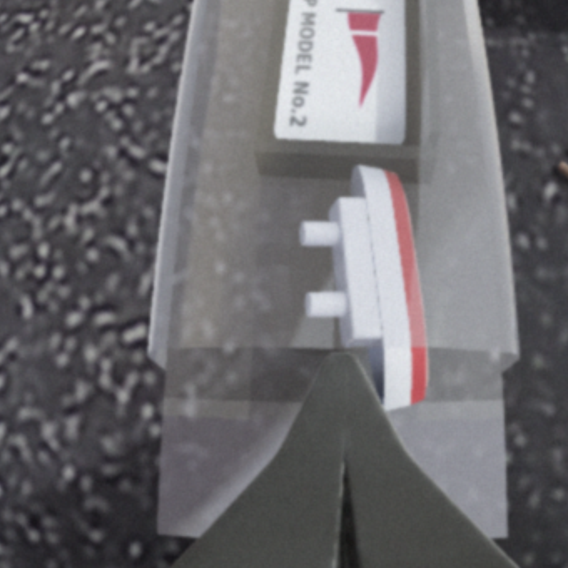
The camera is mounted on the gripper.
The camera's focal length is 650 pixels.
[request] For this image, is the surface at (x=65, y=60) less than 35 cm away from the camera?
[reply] Yes
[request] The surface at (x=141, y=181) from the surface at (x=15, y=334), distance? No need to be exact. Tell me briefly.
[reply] About 4 cm.
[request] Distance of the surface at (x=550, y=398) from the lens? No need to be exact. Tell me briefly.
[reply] Close to 11 cm.
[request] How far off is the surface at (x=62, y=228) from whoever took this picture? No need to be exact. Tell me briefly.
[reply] Estimated at 13 cm.
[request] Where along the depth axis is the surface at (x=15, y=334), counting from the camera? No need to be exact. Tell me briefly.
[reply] About 12 cm from the camera.
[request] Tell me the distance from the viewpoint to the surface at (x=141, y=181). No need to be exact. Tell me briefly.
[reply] It's roughly 13 cm from the lens.
